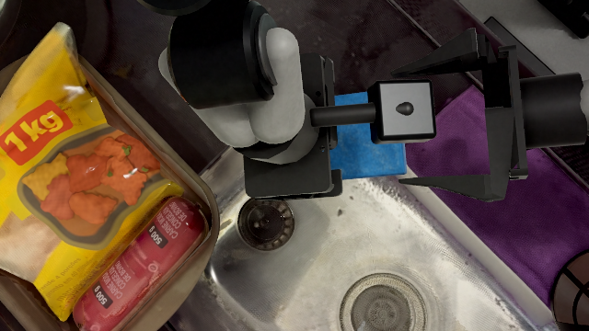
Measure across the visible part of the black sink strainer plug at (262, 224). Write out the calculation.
True size ≈ 8.2 cm
Opposite edges: (237, 222), (294, 227)
Size in the image = √((294 − 237)² + (227 − 222)²) = 57 px
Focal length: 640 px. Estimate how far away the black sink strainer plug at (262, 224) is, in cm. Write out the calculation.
Depth = focal length × true size / size in the image = 640 × 8.2 / 57 = 92.1 cm
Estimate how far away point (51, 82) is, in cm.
71.7
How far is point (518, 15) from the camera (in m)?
1.413
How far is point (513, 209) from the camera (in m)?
0.693
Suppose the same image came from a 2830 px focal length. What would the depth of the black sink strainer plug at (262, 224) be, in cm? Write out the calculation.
Depth = focal length × true size / size in the image = 2830 × 8.2 / 57 = 407.1 cm
